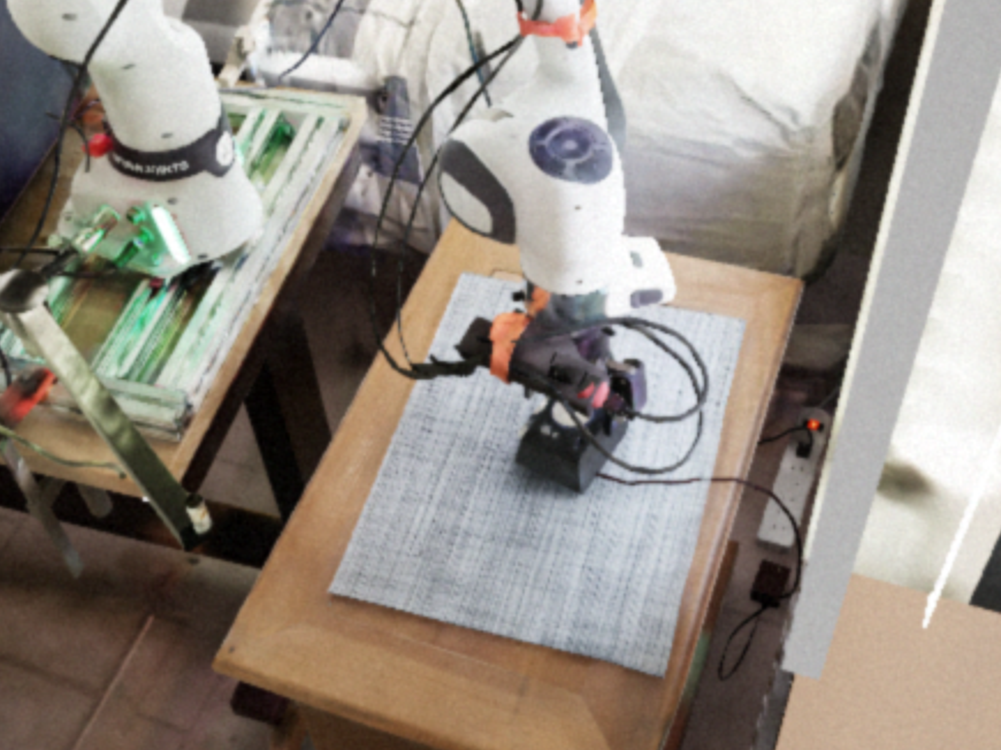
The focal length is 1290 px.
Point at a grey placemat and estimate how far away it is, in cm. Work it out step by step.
Pixel: (429, 539)
Endpoints: (377, 472), (693, 554)
Apparent span = √((693 − 377)² + (554 − 472)²) = 326 px
Real span ≈ 33.1 cm
Distance = focal length × real span ÷ apparent span = 1290 × 33.1 ÷ 326 = 131.0 cm
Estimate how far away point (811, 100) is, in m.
1.593
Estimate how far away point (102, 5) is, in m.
1.072
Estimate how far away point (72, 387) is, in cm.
85.5
